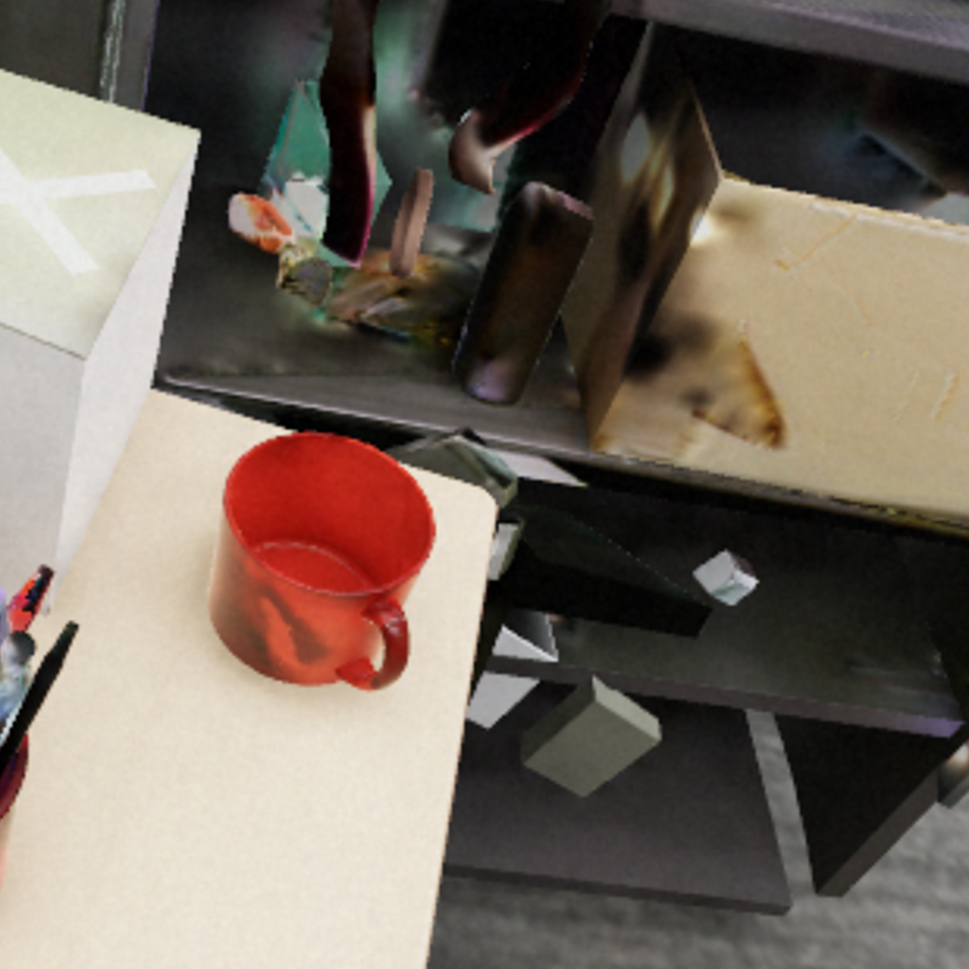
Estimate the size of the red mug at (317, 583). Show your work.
Real span ≈ 11.1 cm
Endpoints: (300, 686), (342, 436)
Span in pixels = √((342 - 300)² + (686 - 436)²) = 254 px
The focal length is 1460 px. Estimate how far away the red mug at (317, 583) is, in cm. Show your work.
Depth = focal length · real span / span in pixels = 1460 · 11.1 / 254 = 63.8 cm
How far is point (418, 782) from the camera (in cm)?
62.1
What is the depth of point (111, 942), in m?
0.55
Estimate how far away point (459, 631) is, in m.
0.68
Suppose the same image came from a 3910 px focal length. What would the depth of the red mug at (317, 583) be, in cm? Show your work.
Depth = focal length · real span / span in pixels = 3910 · 11.1 / 254 = 170.9 cm
